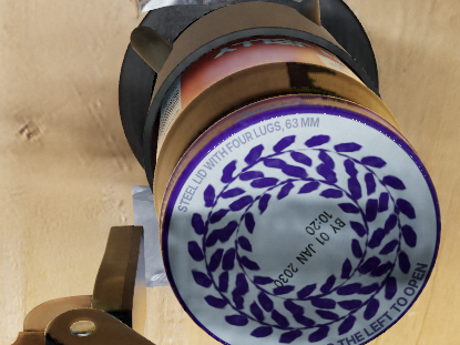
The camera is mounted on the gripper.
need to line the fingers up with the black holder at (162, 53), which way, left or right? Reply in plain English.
Measured against the claw, the black holder at (162, 53) lies left.
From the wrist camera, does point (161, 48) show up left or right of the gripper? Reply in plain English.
Relative to the gripper, point (161, 48) is on the left.
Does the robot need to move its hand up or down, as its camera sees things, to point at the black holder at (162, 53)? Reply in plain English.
To be aimed dead at the black holder at (162, 53), I should move in my camera view up.
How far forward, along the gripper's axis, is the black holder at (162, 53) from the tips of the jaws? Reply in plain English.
To be level with the black holder at (162, 53), the gripper must still advance 107 millimeters.
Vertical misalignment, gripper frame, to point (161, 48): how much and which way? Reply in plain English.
In the gripper's frame, point (161, 48) sits relative to its pointing line, up or down, at 28 millimeters up.
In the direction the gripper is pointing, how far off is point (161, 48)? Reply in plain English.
Moving straight along its axis, the tool tip reaches the level of point (161, 48) after 110 millimeters.
